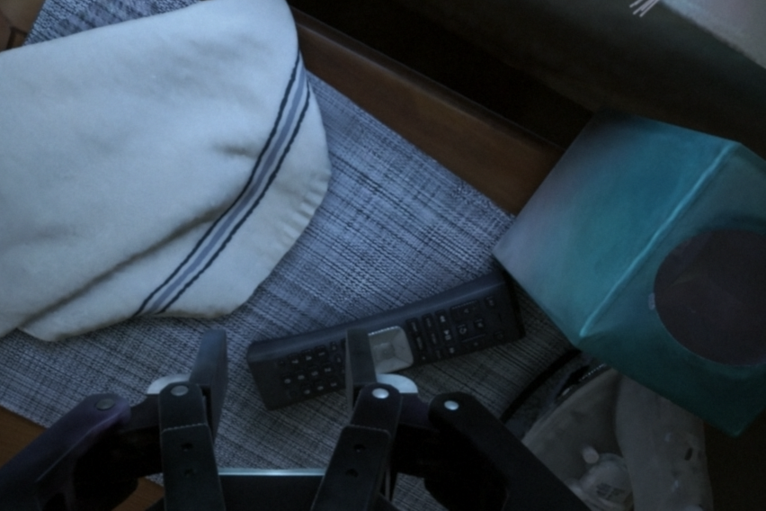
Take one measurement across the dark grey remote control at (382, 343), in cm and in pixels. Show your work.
Real size ≈ 18.7 cm
Endpoints: (255, 383), (518, 301)
Apparent size = sqrt((518 - 255)^2 + (383 - 301)^2) = 275 px
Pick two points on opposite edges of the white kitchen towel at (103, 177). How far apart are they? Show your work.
Real size ≈ 18.6 cm
Endpoints: (67, 36), (139, 315)
Apparent size = sqrt((139 - 67)^2 + (315 - 36)^2) = 288 px
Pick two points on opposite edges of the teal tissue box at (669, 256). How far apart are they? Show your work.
Real size ≈ 11.6 cm
Endpoints: (607, 365), (736, 142)
Apparent size = sqrt((736 - 607)^2 + (365 - 142)^2) = 258 px
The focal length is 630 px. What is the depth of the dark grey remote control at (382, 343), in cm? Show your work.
Distance from the camera = focal length * real size / apparent size = 630 * 18.7 / 275 = 42.8 cm
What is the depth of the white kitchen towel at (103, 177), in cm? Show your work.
Distance from the camera = focal length * real size / apparent size = 630 * 18.6 / 288 = 40.7 cm
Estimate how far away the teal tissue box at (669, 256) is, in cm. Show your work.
Distance from the camera = focal length * real size / apparent size = 630 * 11.6 / 258 = 28.3 cm
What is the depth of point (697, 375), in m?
0.307
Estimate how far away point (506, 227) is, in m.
0.416
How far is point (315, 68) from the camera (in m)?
0.384
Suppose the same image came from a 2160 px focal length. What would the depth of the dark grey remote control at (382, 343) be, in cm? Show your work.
Distance from the camera = focal length * real size / apparent size = 2160 * 18.7 / 275 = 146.9 cm
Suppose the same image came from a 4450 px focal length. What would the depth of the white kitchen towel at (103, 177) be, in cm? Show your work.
Distance from the camera = focal length * real size / apparent size = 4450 * 18.6 / 288 = 287.4 cm
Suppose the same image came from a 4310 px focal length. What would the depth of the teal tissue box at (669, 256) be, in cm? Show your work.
Distance from the camera = focal length * real size / apparent size = 4310 * 11.6 / 258 = 193.8 cm
